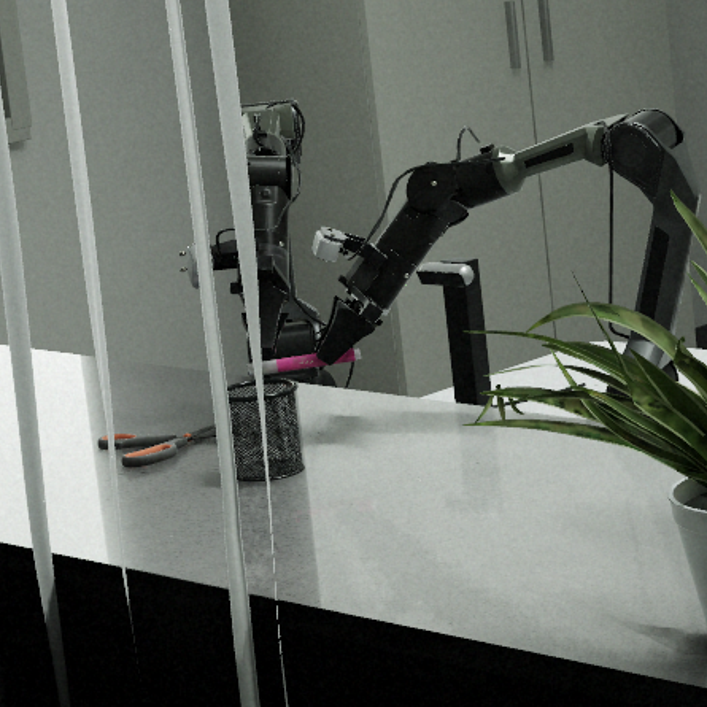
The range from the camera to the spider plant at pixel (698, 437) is 258 cm.
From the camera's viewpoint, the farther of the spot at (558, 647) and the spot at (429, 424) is the spot at (429, 424).
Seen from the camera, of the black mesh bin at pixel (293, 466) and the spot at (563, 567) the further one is the black mesh bin at pixel (293, 466).
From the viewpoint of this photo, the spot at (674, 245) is 345 cm away.
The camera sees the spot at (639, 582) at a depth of 287 cm.
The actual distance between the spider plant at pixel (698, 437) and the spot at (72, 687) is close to 95 cm.
